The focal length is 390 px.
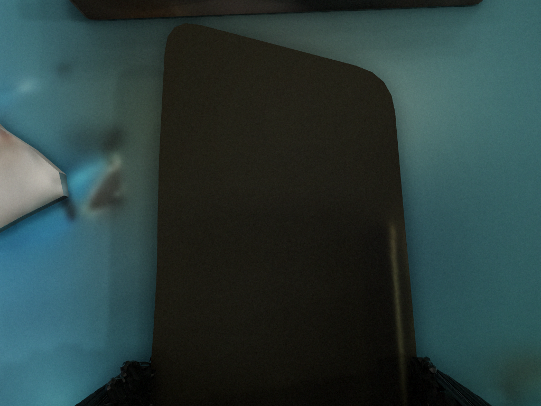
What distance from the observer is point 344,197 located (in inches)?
3.55

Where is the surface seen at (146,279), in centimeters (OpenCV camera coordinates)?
(-3.4, 2.1, 10.8)

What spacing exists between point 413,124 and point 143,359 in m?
0.10

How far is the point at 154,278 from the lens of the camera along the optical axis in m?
0.11

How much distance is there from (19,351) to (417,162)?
121mm

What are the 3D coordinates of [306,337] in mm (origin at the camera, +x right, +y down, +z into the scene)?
(8, 30, 88)

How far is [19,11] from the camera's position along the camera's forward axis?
0.390 ft

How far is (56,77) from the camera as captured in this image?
116 mm

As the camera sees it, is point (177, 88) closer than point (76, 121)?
Yes

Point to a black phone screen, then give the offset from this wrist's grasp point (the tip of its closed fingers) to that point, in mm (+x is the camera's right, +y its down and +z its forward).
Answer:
(307,260), offset (6, -29, -2)

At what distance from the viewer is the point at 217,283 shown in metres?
0.09

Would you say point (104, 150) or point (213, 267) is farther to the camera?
point (104, 150)

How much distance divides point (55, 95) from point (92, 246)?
0.151 ft

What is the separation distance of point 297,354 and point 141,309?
4.6 cm

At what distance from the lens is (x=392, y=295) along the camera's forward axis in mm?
88

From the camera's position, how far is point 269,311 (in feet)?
0.29

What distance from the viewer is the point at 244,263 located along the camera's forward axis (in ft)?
0.29

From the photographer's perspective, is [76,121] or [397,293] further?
[76,121]
